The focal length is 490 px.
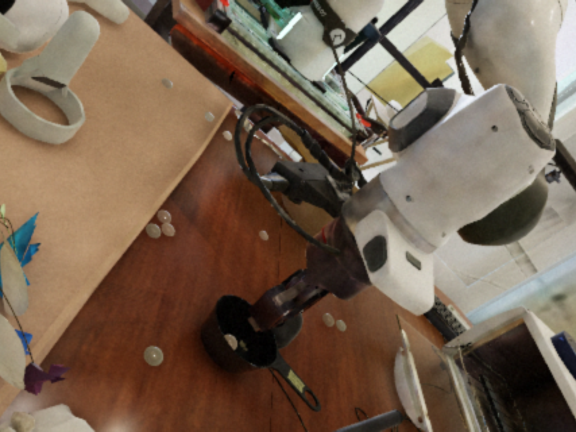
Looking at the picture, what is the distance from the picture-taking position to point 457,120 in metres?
0.41

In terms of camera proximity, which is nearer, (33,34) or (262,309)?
(262,309)

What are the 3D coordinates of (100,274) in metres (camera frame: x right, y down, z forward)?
(-0.186, 0.058, 0.487)

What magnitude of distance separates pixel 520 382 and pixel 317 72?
2.609 feet

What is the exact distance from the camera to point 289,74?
1.09m

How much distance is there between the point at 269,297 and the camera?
459mm

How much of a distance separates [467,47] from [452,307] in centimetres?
81.2

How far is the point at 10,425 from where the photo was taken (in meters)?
0.34

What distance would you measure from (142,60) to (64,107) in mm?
280

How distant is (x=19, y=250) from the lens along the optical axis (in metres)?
0.41

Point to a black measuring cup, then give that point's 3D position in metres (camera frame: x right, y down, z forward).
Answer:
(258,357), at (-0.034, 0.162, 0.568)

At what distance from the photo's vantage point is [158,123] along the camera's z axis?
2.458 ft

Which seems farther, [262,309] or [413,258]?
[262,309]

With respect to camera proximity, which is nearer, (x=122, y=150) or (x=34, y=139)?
(x=34, y=139)

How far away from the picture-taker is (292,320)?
637 mm

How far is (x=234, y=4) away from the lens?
1.06m

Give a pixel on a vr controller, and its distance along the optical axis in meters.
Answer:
[76,29], 0.506 meters

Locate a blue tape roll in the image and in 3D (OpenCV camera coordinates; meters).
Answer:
(571, 353), at (0.478, 0.231, 0.839)

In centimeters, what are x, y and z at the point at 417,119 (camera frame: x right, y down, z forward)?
(12.0, -9.0, 46.0)

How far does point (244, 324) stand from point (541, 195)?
0.33 m
